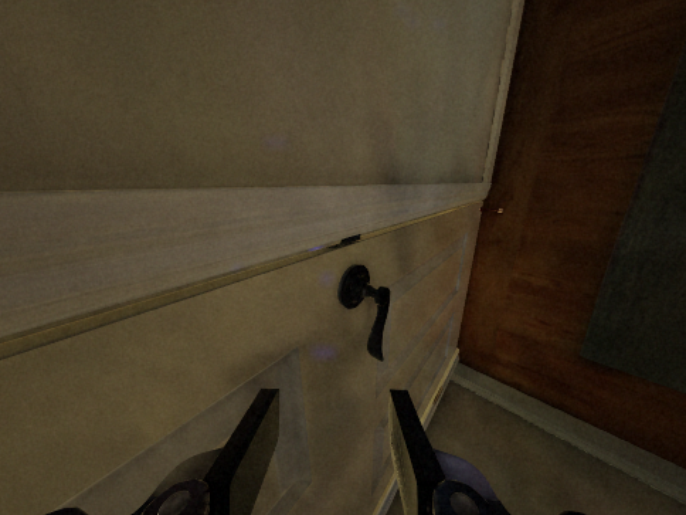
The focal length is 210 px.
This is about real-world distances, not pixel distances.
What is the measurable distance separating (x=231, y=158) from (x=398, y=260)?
317 millimetres

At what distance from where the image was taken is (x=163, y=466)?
17.6 cm

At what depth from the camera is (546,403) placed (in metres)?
0.96

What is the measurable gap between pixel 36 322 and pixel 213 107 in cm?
15.2

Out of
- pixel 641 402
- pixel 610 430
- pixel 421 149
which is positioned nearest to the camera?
pixel 421 149

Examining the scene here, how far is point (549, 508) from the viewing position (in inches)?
26.25

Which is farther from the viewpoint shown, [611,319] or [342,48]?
[611,319]

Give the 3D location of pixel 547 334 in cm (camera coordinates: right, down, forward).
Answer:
(87.4, 31.9, 89.1)

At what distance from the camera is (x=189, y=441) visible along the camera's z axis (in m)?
0.19

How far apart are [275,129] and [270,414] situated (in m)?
0.19

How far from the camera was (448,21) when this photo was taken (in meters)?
0.36

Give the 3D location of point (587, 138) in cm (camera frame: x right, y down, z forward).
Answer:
(81.5, -40.2, 67.8)

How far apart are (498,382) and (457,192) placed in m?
1.07

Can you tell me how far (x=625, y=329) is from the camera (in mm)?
733

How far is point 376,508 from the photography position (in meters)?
0.62

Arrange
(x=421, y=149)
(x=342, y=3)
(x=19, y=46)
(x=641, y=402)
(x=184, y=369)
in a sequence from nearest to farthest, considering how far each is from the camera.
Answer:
(x=19, y=46) < (x=184, y=369) < (x=342, y=3) < (x=421, y=149) < (x=641, y=402)

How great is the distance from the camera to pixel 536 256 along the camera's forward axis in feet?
2.78

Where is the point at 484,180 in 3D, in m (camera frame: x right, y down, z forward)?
(0.546, -0.301, 0.798)

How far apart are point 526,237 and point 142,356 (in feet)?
3.76

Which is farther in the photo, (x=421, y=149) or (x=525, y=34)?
(x=525, y=34)

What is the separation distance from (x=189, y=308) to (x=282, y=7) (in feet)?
0.79

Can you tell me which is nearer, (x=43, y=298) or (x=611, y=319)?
(x=43, y=298)

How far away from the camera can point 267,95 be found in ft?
0.55
